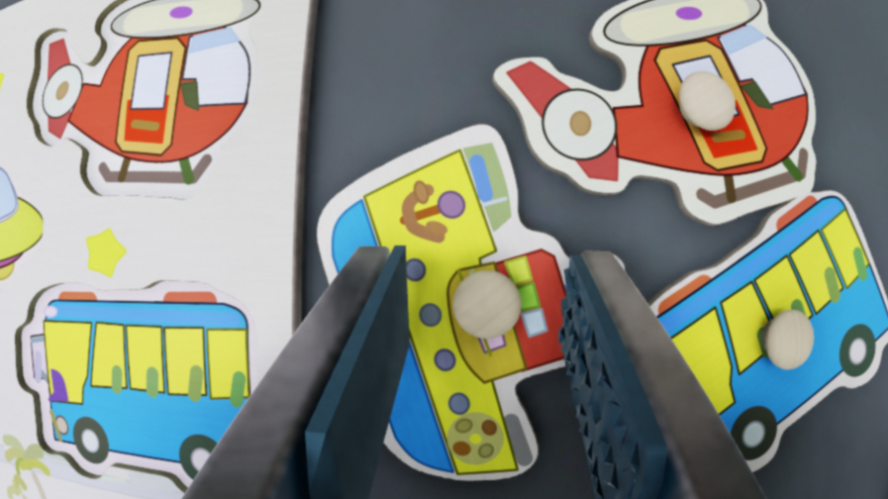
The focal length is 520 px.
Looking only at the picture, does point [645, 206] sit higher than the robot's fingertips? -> Yes.
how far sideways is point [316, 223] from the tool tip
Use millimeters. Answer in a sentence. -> To line the gripper up with point [316, 223], it needs to move 38 millimetres to the left.
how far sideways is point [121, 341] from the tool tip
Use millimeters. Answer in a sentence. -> To line the gripper up with point [121, 341], it needs to move 91 millimetres to the left.
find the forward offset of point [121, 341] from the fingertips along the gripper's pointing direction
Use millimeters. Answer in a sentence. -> Counting only the direction the gripper points, point [121, 341] is ahead of the jaw tips by 8 millimetres.
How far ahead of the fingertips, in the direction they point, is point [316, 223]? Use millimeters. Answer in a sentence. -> The forward offset of point [316, 223] from the gripper's fingertips along the gripper's pointing direction is 23 millimetres.
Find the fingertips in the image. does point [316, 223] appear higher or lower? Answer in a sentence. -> Point [316, 223] is higher in the image.
